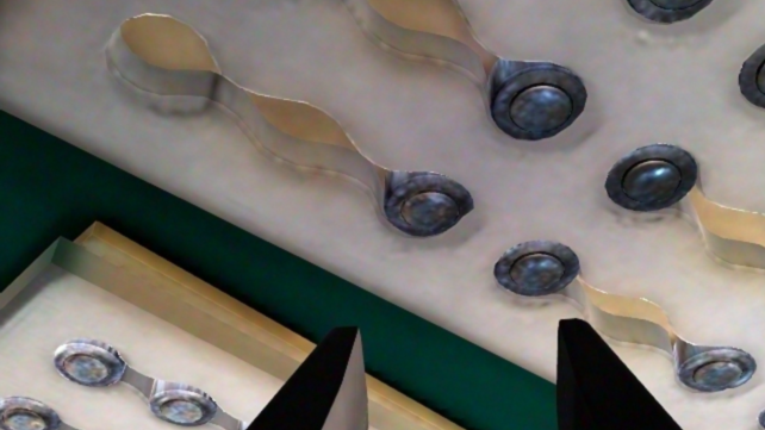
To grasp the short metallic cylinder located at column 651, row 187, what opening width is needed?
=> ~12 mm
